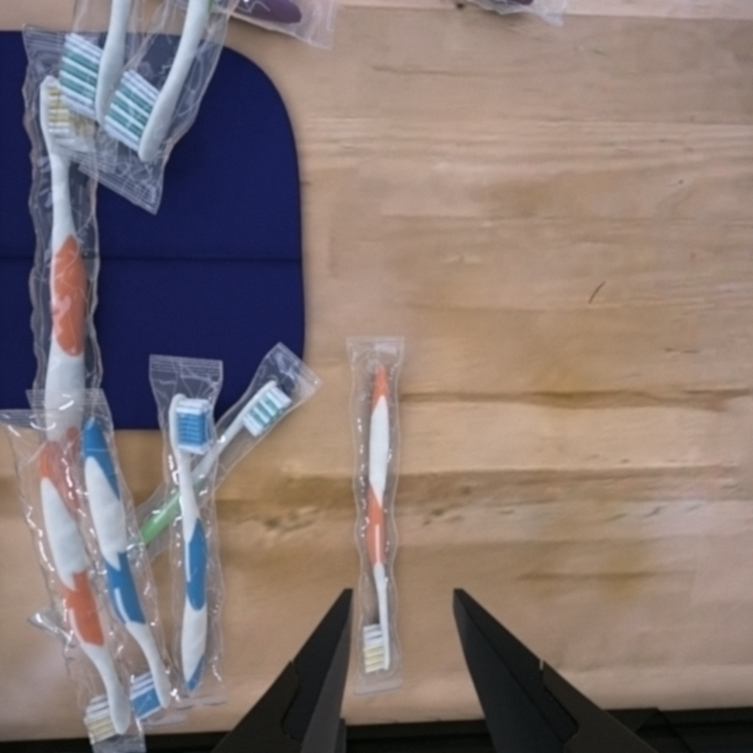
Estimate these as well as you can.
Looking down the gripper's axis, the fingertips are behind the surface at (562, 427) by 57 millimeters.
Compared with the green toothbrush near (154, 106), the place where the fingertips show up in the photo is lower.
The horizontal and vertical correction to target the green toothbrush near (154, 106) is 99 millimeters to the left and 190 millimeters up.
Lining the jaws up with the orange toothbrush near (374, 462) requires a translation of 11 millimeters to the left and 35 millimeters up.
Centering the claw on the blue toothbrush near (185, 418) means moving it 93 millimeters to the left and 64 millimeters up.
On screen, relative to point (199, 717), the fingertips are higher.
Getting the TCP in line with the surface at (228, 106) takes 82 millimeters to the left and 210 millimeters up.
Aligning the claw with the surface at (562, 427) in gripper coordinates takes 100 millimeters to the right and 48 millimeters up.
